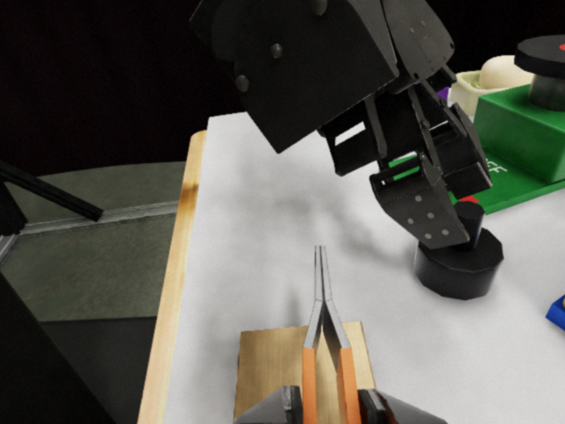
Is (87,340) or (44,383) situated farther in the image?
(87,340)

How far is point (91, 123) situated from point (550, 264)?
1.792 metres

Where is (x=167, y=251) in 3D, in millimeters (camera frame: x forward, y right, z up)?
(1286, -383, -132)

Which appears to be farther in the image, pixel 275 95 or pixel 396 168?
pixel 396 168

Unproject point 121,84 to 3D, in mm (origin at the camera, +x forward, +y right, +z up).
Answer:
(1593, -651, 515)

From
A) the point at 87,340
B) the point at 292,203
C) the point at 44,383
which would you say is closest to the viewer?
the point at 292,203

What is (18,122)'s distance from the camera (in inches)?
65.25

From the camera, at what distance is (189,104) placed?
1.634 m

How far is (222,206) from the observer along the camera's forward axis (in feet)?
1.290

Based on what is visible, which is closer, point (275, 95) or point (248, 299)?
point (275, 95)

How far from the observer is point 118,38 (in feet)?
4.877

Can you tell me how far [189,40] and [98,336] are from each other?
1.191 metres

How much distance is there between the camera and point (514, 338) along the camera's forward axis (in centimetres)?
23.9

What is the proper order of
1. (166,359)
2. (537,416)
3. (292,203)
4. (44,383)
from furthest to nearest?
(44,383), (292,203), (166,359), (537,416)

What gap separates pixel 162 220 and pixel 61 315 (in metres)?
0.458

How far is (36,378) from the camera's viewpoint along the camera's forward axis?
411mm

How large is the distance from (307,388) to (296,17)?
0.507 feet

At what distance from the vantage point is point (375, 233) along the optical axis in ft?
1.103

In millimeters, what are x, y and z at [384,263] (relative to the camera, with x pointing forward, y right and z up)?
(304, 83, -42)

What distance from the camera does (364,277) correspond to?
29.4 centimetres

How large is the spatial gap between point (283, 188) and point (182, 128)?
4.583 ft

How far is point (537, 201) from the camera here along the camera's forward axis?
1.147ft

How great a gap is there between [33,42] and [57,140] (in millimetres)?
396
